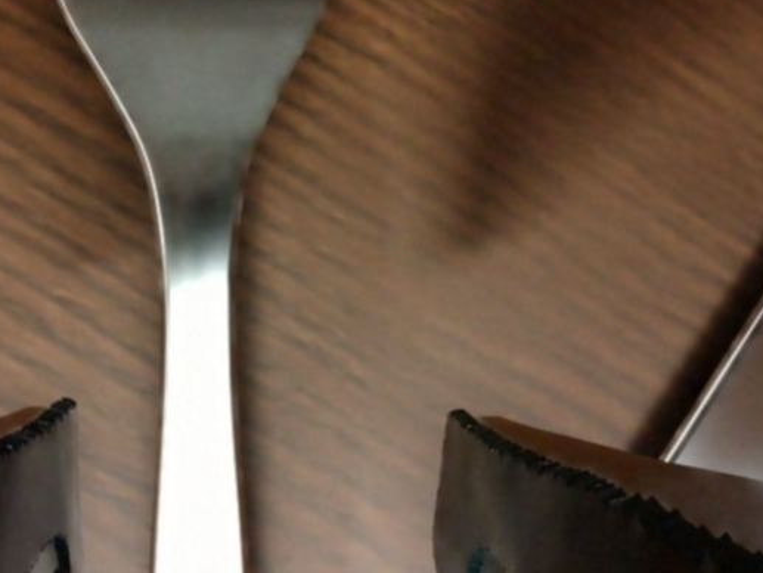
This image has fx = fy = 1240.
Along the tool's pointing axis, how far past the tip is the surface at column 351, row 467 (cm)? Just the number.

2.2

Measure how far the surface at column 194, row 445 is from the gripper's fingertips. Report lengths in cm. Just the number.

1.3

What's the horizontal offset of the surface at column 351, row 467 from the tool tip in this view (cm)? Just the number. Positive means right.

1.0

